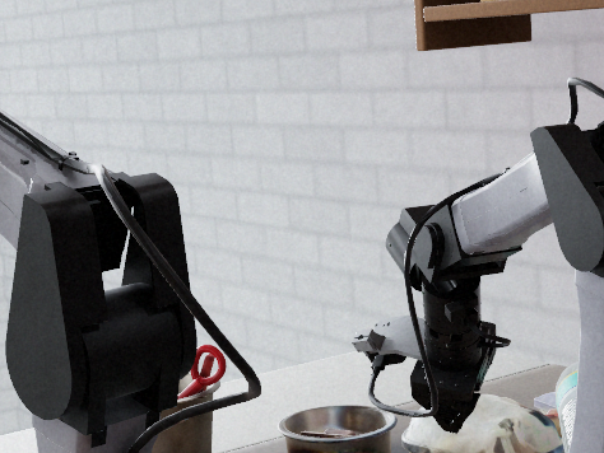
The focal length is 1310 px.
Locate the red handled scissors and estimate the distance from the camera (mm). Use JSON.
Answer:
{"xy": [222, 368], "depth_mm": 1480}

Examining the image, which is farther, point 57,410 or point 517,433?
point 517,433

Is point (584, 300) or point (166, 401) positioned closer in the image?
point (166, 401)

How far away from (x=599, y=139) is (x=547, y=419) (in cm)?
57.8

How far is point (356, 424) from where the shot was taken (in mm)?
1571

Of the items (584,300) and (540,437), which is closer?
(584,300)

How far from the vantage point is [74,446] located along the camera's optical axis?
73.1 cm

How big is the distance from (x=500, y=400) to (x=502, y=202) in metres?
0.50

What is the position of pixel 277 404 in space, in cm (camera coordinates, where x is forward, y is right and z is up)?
(197.6, -3.7, -26.8)

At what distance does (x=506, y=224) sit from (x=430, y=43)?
1.20 meters

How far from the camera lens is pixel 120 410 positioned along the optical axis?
75.5 centimetres

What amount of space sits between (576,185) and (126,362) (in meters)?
0.43

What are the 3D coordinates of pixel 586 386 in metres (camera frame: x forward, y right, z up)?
(1.063, 0.229, -0.129)

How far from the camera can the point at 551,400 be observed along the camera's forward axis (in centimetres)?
174.6

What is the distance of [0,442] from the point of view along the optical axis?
1.88 m

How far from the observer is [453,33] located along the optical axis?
7.672ft

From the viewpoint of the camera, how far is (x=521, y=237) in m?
1.18

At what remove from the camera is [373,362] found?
1.38 meters
